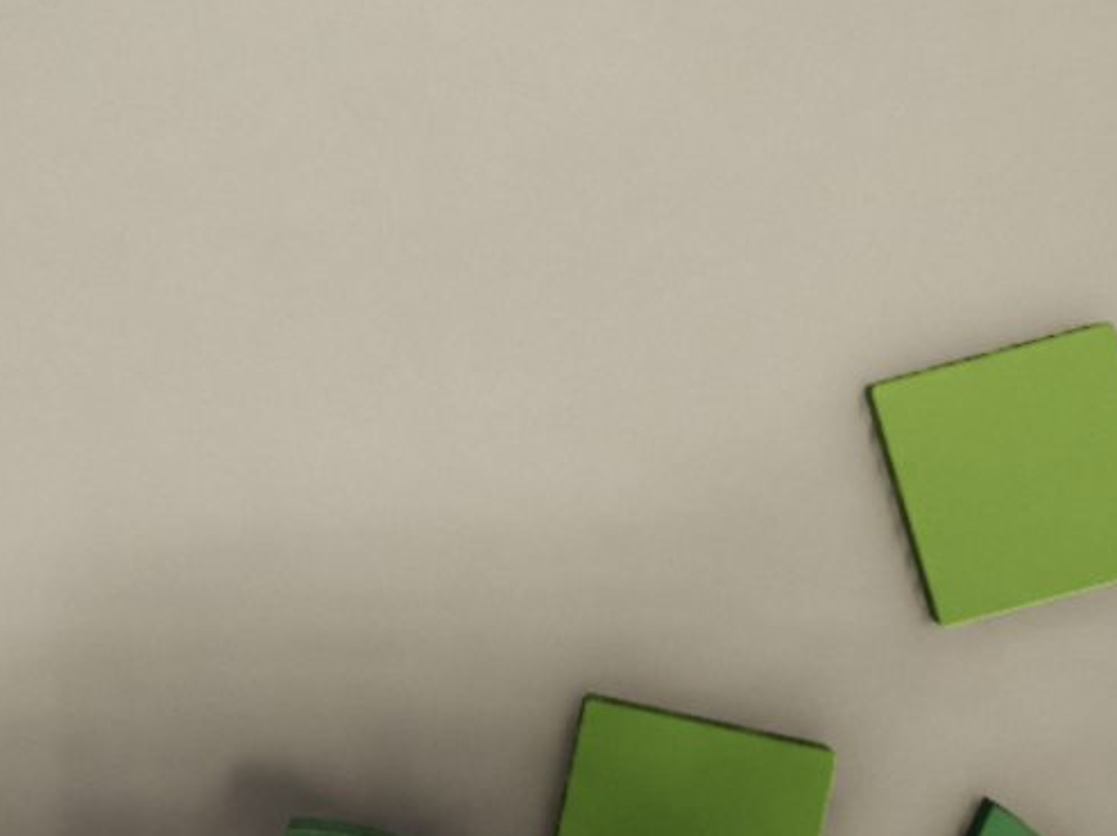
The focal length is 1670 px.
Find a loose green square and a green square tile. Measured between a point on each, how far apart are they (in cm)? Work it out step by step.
Loose green square: pixel (669, 803), depth ~ 16.9 cm
Green square tile: pixel (1038, 456), depth ~ 17.1 cm
Difference in the image plane ~ 5.1 cm
Depth difference = 17.1 - 16.9 = 0.2 cm
Total distance = sqrt(difference in the image plane**2 + depth difference**2) = sqrt(5.1**2 + 0.2**2) = 5.1 cm
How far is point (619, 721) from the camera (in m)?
0.170
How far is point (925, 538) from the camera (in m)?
0.170
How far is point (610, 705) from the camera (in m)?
0.170
